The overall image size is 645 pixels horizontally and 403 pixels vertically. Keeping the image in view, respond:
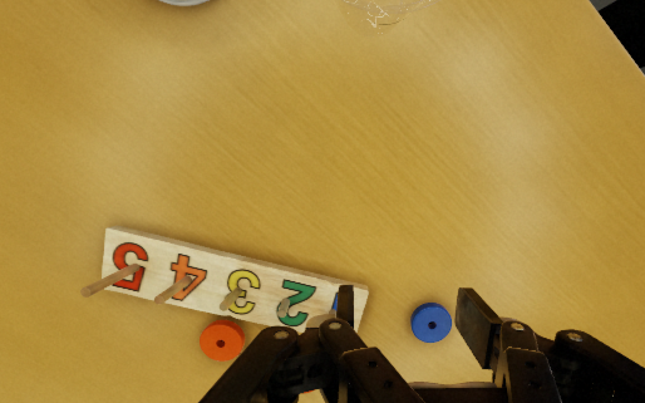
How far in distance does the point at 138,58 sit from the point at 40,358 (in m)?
0.276

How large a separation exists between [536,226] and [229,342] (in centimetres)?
29.0

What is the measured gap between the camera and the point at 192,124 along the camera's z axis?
276mm

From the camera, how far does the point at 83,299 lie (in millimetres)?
307

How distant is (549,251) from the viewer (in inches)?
10.35

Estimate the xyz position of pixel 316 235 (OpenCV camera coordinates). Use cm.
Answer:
(-0.1, 3.1, 28.0)

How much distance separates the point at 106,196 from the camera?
0.954ft

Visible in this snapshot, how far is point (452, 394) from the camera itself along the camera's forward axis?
0.079 m

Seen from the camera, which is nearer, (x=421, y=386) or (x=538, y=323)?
(x=421, y=386)

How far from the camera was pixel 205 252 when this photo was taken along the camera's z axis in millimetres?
277

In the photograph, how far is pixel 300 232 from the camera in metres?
0.281

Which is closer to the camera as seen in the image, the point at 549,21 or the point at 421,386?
the point at 421,386

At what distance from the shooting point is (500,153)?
256mm

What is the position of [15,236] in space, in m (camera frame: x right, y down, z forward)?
(-0.243, 0.033, 0.303)

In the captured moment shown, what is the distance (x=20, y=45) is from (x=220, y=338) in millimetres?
259

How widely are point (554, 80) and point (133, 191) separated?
34.7 centimetres

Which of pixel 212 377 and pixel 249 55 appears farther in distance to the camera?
pixel 212 377
